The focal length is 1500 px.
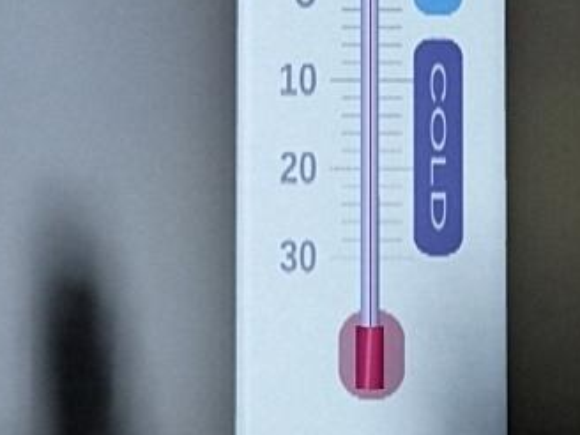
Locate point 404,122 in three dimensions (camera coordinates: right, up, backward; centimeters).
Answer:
(1.3, 1.1, -17.0)

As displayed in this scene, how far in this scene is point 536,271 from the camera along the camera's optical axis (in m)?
0.180

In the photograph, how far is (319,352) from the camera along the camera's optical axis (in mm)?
170

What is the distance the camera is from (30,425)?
0.178 meters

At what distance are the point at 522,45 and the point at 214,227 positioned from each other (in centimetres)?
4.3

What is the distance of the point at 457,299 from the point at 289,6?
0.038 metres

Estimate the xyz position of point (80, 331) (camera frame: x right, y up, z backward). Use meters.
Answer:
(-0.025, -0.013, -0.178)

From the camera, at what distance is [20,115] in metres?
0.177

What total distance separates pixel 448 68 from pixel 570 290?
3.1cm

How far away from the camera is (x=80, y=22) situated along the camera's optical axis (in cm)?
17.7

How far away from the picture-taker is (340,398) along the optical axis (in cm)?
17.1

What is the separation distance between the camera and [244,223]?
17.0cm

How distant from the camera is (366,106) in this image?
0.169 meters

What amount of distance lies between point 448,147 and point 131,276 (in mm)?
40

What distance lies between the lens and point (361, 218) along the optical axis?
0.558 ft

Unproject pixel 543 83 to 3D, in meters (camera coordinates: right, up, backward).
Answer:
(0.030, 0.016, -0.179)
